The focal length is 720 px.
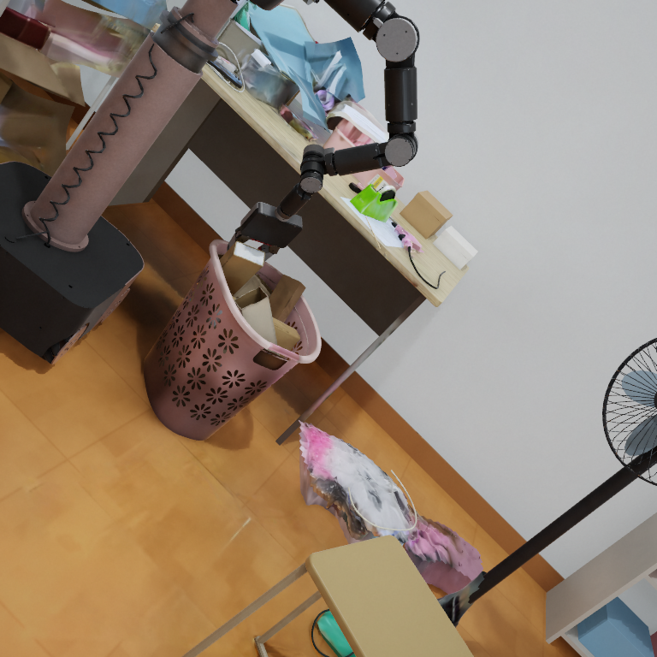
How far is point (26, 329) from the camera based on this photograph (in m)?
1.86

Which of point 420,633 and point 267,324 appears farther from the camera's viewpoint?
point 267,324

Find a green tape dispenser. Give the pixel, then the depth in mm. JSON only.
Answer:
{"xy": [373, 200], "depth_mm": 2268}

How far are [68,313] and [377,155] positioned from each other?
876 millimetres

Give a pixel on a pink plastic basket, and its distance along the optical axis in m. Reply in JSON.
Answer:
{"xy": [168, 411], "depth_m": 2.129}

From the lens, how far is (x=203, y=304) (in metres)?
2.14

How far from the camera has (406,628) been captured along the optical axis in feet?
4.71

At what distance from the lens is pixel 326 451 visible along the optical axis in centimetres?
234.1

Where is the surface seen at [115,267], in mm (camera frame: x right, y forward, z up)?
(-613, 2081, 176)

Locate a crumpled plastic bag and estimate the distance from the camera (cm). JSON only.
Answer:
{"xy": [359, 511], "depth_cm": 224.2}

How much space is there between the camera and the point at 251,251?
6.663 ft

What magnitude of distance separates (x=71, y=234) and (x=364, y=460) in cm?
117.9

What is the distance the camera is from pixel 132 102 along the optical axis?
1.78m

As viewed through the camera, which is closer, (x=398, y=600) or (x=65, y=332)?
(x=398, y=600)

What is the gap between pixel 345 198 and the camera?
228.9 cm

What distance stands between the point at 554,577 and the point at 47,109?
2.77 metres

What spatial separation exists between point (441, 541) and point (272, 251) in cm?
114.8

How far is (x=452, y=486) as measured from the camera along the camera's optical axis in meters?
3.13

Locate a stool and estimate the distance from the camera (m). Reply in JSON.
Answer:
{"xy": [367, 603], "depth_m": 1.406}

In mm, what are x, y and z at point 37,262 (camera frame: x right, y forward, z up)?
(-739, 1839, 168)

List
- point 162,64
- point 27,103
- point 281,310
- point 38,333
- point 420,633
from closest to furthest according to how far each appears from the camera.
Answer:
point 420,633
point 162,64
point 38,333
point 281,310
point 27,103

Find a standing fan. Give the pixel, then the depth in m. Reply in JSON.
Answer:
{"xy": [647, 457], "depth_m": 1.944}
